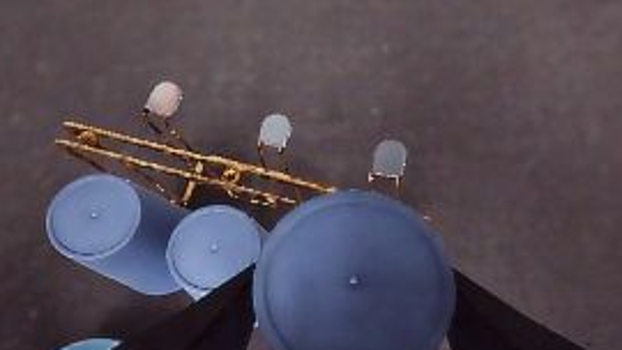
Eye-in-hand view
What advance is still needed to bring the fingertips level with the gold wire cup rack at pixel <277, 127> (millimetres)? Estimated 130 millimetres.
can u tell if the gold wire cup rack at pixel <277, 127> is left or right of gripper From what I can see, left.
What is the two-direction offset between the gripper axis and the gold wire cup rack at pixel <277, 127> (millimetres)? You'd move 47 millimetres to the left and 28 millimetres up.
